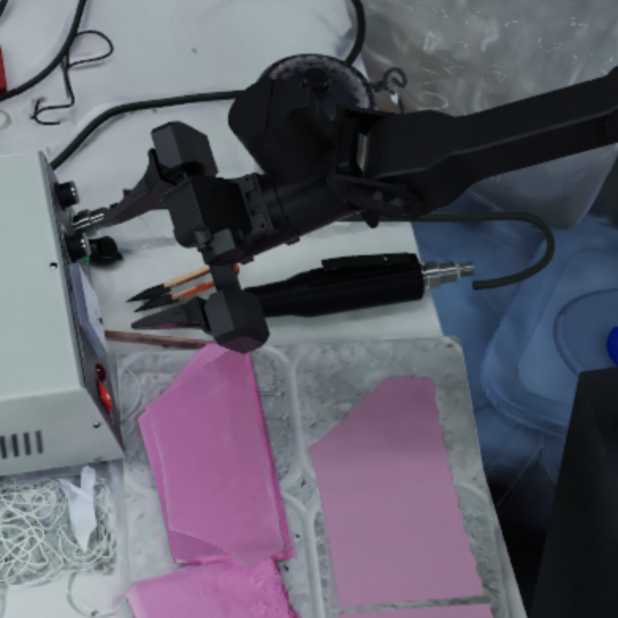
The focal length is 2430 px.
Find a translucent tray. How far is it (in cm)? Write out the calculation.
Pixel: (331, 379)
Opposite edges: (280, 583), (495, 545)
Apparent size = √((495 - 280)² + (583 - 545)²) = 218 px
Actual size ≈ 17.9 cm
Distance from the camera = focal length × actual size / apparent size = 2430 × 17.9 / 218 = 199.5 cm
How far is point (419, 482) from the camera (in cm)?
202.2
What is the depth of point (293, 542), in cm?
199.3
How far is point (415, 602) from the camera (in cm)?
195.2
